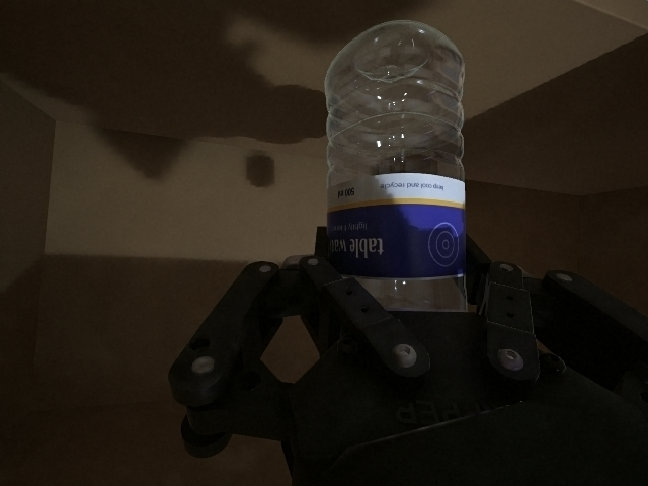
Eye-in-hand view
Find the depth of pixel (260, 58).
1. 10 cm 2. 21 cm
2
Find the depth of pixel (4, 270).
1. 14 cm 2. 7 cm 3. 28 cm
3
Find the depth of pixel (159, 62).
1. 22 cm 2. 10 cm
1
Find the depth of pixel (266, 328).
1. 12 cm 2. 5 cm
1
Find the depth of pixel (624, 288).
1. 258 cm 2. 50 cm 3. 149 cm 4. 86 cm
2
Find the depth of pixel (267, 480).
1. 25 cm 2. 16 cm
1
